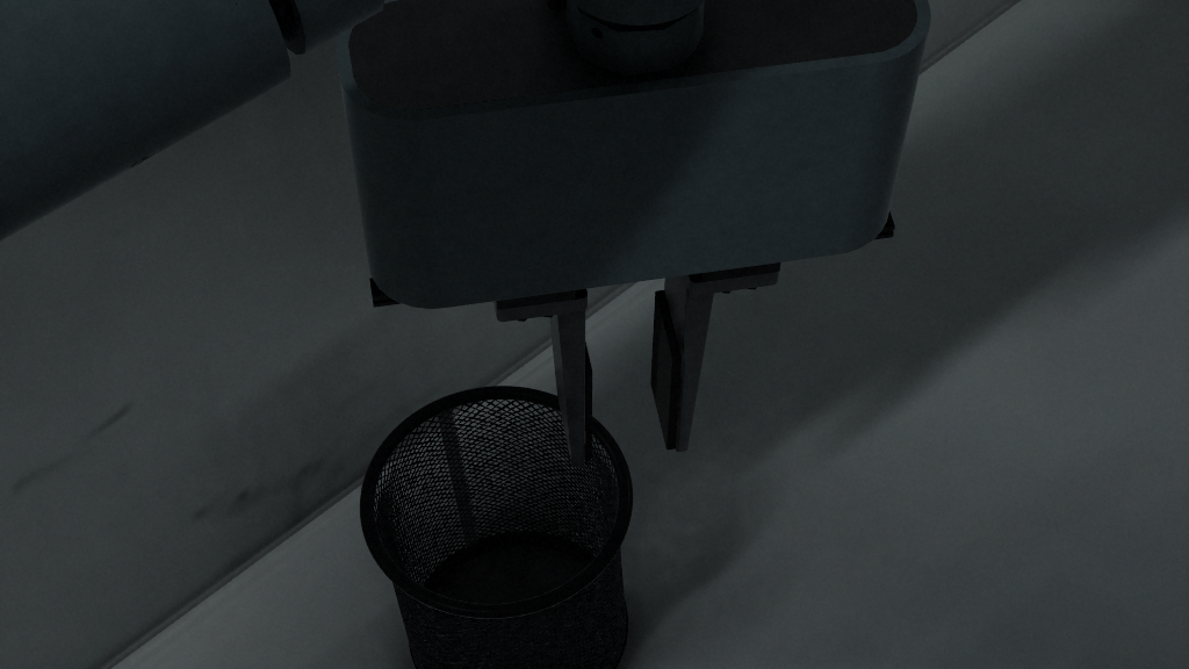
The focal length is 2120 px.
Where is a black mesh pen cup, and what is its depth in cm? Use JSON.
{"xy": [531, 588], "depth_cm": 82.3}
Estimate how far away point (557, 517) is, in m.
0.819
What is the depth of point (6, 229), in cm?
39.3
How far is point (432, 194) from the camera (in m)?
0.571
